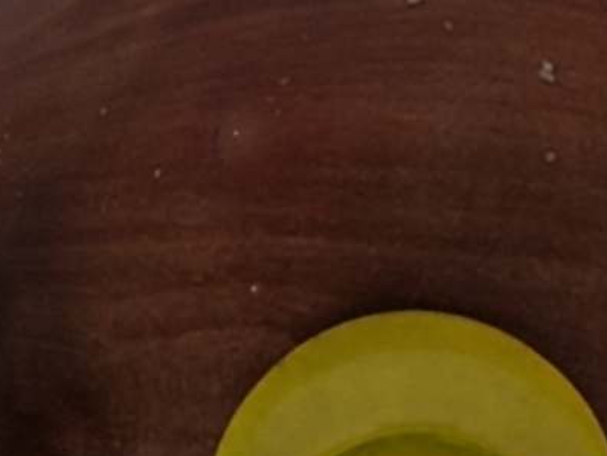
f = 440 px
How much distance separates the camera from the point at x=72, y=304 (inches)? Number only.
Answer: 6.2
Estimate the true distance between the point at x=92, y=340 and the point at x=485, y=165. Measure in inches. Number only.
Answer: 5.9
What distance is there between the point at x=131, y=392 and the point at x=128, y=235 (inches)? Number only.
Answer: 2.2
Quick one: the point at x=131, y=392 or the point at x=301, y=430, which is farther out from the camera?
Answer: point at x=131, y=392
What's the straight distance from the point at x=447, y=421 over to the point at x=72, y=304 (inches)? Number only.
Answer: 5.7
camera to the point at x=92, y=340 distance pls
Measure in inches. Number only.
Answer: 5.9
